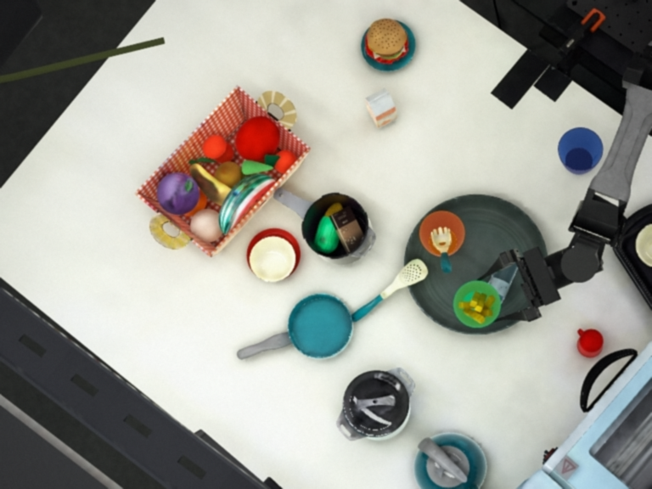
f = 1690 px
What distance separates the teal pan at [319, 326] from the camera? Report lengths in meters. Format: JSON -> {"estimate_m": 2.98}
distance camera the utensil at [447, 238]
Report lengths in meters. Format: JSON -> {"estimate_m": 2.96}
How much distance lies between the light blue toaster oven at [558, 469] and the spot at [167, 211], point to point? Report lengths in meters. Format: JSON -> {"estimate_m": 0.81}
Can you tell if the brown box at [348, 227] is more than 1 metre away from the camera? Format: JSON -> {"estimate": true}
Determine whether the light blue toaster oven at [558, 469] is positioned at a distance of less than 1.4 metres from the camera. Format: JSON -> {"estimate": false}
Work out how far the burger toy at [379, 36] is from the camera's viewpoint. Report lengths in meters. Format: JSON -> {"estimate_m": 3.01}
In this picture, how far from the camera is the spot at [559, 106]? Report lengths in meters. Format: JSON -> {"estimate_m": 3.02}
